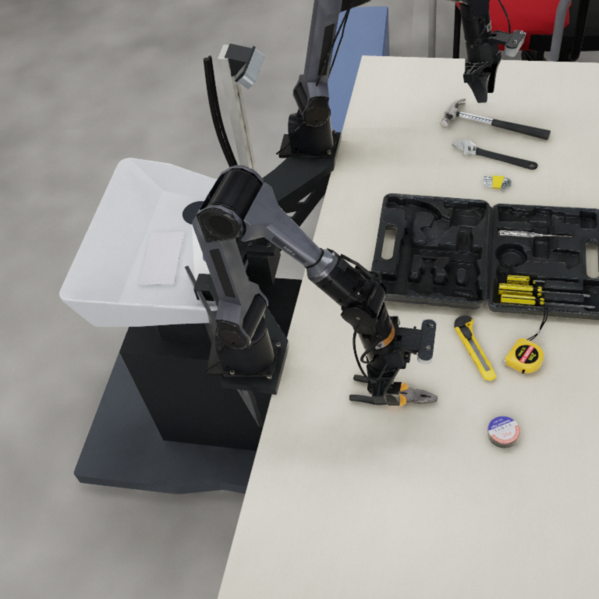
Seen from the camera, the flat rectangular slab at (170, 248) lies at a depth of 6ft.
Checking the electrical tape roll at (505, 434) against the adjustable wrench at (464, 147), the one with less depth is the electrical tape roll.
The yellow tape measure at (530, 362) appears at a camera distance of 5ft.
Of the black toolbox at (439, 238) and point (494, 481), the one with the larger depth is the black toolbox at (439, 238).
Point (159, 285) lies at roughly 6ft from the camera.
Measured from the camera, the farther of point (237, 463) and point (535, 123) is point (237, 463).
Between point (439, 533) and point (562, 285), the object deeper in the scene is point (562, 285).
